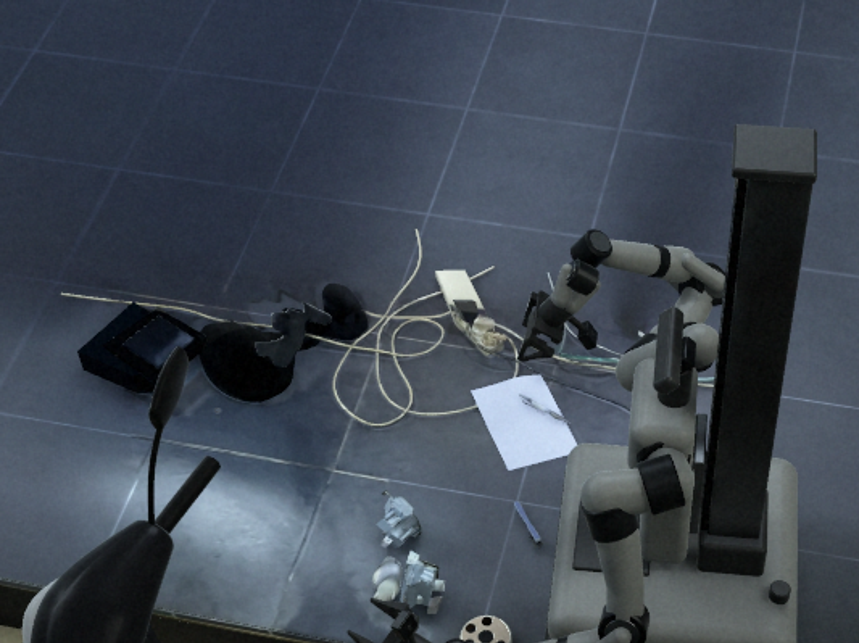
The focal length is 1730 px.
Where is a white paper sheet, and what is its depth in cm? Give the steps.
Position in the image: (522, 426)
Opposite edges: (491, 435), (557, 404)
Apparent size = √((557 − 491)² + (435 − 404)²) = 73 px
Physical size ≈ 16.9 cm
Distance = focal length × physical size ÷ apparent size = 1730 × 16.9 ÷ 73 = 400.5 cm
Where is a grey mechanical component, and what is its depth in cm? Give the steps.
Position in the image: (400, 519)
Opposite edges: (391, 494), (402, 544)
Apparent size = √((402 − 391)² + (544 − 494)²) = 51 px
Physical size ≈ 10.6 cm
Distance = focal length × physical size ÷ apparent size = 1730 × 10.6 ÷ 51 = 359.6 cm
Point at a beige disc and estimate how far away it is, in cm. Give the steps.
Position in the image: (502, 626)
Opposite edges: (462, 630), (508, 630)
Apparent size = 508 − 462 = 46 px
Physical size ≈ 9.5 cm
Distance = focal length × physical size ÷ apparent size = 1730 × 9.5 ÷ 46 = 357.3 cm
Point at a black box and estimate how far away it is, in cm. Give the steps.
Position in the image: (131, 365)
Opposite edges: (106, 380), (176, 319)
Apparent size = √((176 − 106)² + (380 − 319)²) = 93 px
Physical size ≈ 20.9 cm
Distance = focal length × physical size ÷ apparent size = 1730 × 20.9 ÷ 93 = 388.8 cm
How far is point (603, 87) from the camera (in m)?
4.643
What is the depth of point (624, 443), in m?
3.818
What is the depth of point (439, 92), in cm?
464.1
